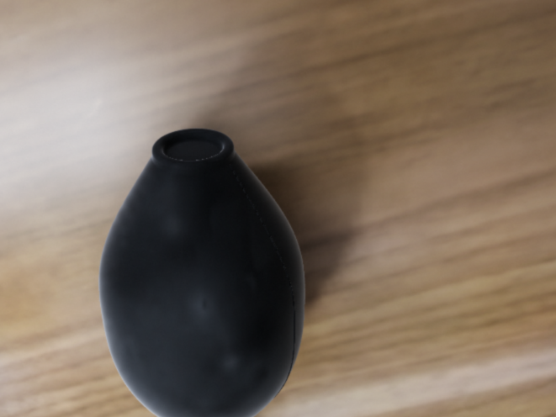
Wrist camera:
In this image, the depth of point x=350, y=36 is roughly 17.3 cm.
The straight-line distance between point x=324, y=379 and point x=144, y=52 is 12.2 cm.
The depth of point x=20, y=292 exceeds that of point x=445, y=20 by 3.6 cm.
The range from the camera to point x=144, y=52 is 17.4 cm.
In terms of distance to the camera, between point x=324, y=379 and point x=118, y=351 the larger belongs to point x=324, y=379.
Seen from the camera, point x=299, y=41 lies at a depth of 17.3 cm.
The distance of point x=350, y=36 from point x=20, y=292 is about 12.6 cm.
